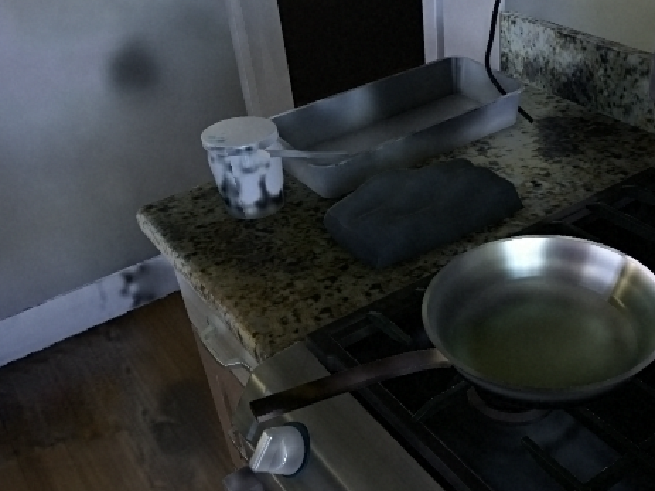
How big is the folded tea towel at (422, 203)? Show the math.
Real size ~ 21.5 cm
Edge pixels: (335, 239), (497, 174)
Size in pixels = sqrt((497 - 335)**2 + (239 - 174)**2) = 175 px
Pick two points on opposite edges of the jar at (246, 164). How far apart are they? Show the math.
Real size ~ 12.9 cm
Edge pixels: (235, 117), (260, 217)
Size in pixels = sqrt((260 - 235)**2 + (217 - 117)**2) = 103 px
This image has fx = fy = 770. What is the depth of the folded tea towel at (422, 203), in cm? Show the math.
Distance = focal length * real size / size in pixels = 770 * 21.5 / 175 = 94.6 cm
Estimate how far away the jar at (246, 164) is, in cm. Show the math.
Distance = focal length * real size / size in pixels = 770 * 12.9 / 103 = 96.4 cm
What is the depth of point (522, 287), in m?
0.75
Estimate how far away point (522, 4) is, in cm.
121.8
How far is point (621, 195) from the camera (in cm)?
91.2
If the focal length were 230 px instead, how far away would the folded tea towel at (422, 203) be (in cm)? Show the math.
Distance = focal length * real size / size in pixels = 230 * 21.5 / 175 = 28.3 cm
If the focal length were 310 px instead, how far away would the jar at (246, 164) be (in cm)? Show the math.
Distance = focal length * real size / size in pixels = 310 * 12.9 / 103 = 38.8 cm
